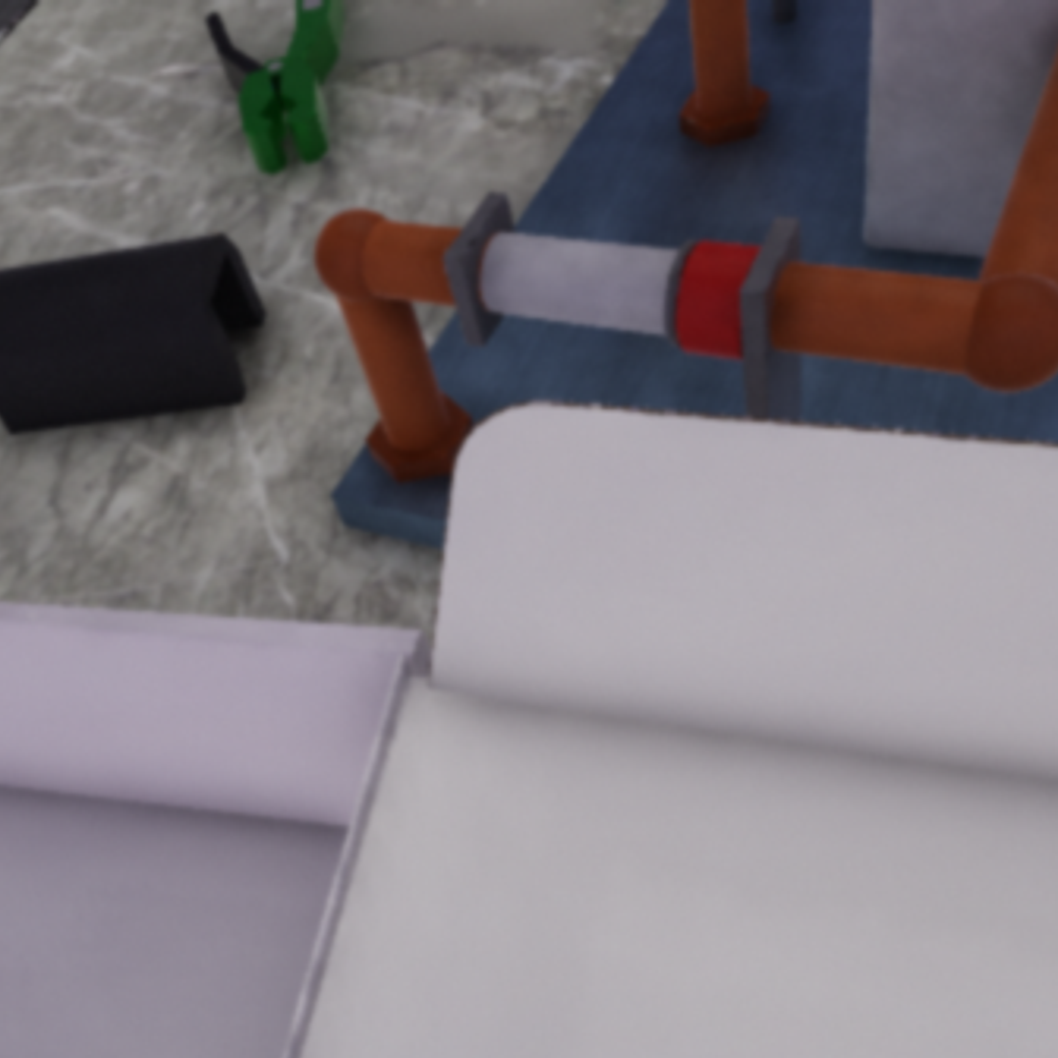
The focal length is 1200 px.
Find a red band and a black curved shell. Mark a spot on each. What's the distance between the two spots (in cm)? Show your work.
Red band: pixel (710, 316), depth ≈ 21.7 cm
Black curved shell: pixel (136, 341), depth ≈ 33.6 cm
Difference across the image ≈ 13.7 cm
Depth difference = 33.6 - 21.7 = 11.9 cm
Distance = √(difference across the image² + depth difference²) = √(13.7² + 11.9²) = 18.1 cm
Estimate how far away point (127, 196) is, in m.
0.45
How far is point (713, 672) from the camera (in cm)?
18.0
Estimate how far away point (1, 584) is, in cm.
32.4
